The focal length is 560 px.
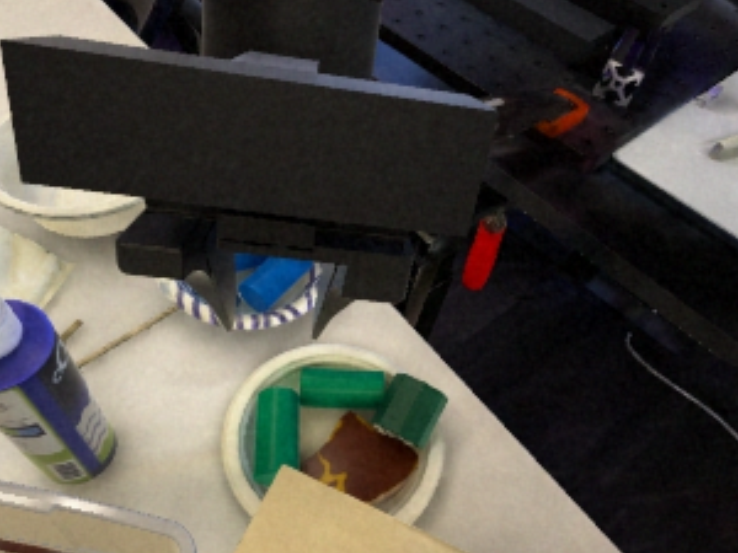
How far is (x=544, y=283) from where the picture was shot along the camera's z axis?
1555 mm

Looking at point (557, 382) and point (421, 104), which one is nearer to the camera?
point (421, 104)

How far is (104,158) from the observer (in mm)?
108

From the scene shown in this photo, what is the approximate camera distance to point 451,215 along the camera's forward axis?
0.387ft

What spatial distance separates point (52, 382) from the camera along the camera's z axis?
0.870 ft

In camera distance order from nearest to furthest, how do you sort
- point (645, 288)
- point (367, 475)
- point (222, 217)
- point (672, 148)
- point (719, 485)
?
1. point (222, 217)
2. point (645, 288)
3. point (367, 475)
4. point (672, 148)
5. point (719, 485)

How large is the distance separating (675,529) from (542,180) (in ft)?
3.668

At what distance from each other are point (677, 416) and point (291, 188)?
147.8 centimetres

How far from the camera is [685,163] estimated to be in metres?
0.392

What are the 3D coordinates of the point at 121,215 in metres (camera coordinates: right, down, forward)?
(-0.200, -0.047, 0.448)

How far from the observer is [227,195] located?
113 millimetres

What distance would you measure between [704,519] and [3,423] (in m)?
1.356

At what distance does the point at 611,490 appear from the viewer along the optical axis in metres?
1.188

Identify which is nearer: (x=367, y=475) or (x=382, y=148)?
(x=382, y=148)

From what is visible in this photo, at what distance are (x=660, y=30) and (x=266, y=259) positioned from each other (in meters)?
0.339

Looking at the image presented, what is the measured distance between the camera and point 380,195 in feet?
0.378

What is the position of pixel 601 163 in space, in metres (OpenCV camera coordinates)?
(0.153, -0.073, 0.390)

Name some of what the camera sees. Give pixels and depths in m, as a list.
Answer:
- green block (266,458): 0.339 m
- spray bottle (30,387): 0.253 m
